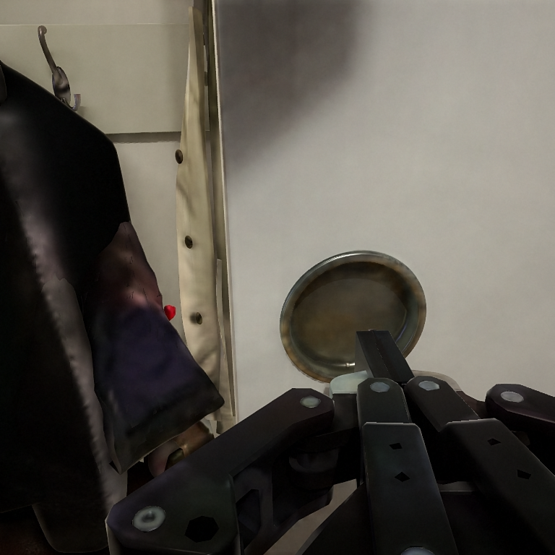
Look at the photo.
For this photo, is the surface at column 118, row 412 or the surface at column 62, row 75 closer to the camera? Answer: the surface at column 118, row 412
In this photo, does the surface at column 466, row 496 lie less than 5 cm from the point the shot was taken from? Reply YES or NO. Answer: NO
i need the depth for the surface at column 454, row 209 Answer: 19.0 cm
